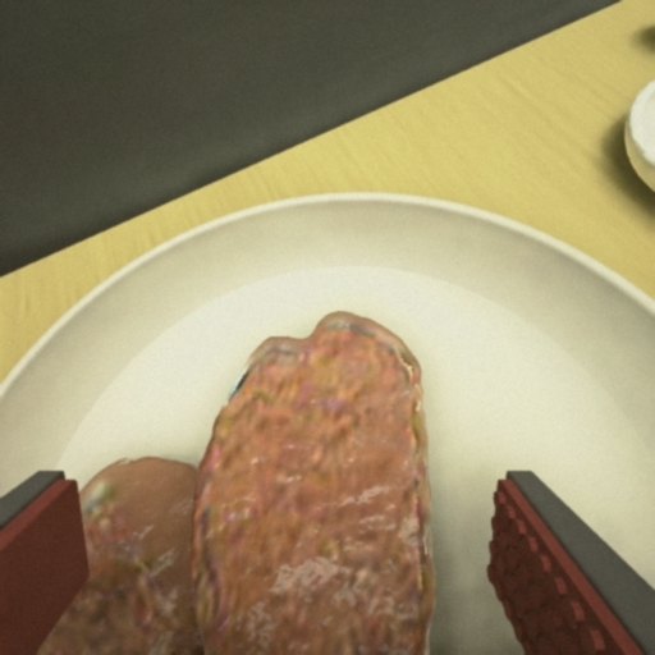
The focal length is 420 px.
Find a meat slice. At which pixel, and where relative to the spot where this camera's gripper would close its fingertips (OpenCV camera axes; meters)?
(282, 503), offset (-0.004, 0.009, 0.019)

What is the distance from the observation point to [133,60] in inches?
8.21

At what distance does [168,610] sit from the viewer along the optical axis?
4.30 inches

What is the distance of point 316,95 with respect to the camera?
26.3cm

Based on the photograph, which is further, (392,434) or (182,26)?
(182,26)

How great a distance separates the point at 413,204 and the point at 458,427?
7.2 centimetres

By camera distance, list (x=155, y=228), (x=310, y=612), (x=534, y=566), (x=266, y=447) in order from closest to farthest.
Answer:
(x=534, y=566) < (x=310, y=612) < (x=266, y=447) < (x=155, y=228)

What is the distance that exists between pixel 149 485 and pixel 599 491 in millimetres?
128

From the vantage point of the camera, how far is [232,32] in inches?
8.55

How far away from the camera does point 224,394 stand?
147 mm

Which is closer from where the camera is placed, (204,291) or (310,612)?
(310,612)

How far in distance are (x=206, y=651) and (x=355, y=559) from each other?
0.037 m

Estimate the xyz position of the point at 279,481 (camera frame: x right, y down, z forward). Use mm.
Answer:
(-13, 41, 111)

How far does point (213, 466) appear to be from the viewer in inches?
4.55

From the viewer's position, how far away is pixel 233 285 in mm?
160

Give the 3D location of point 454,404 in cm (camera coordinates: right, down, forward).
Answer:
(4.0, 2.4, 13.3)

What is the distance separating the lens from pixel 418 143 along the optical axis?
7.61 inches

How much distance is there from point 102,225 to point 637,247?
0.275 m
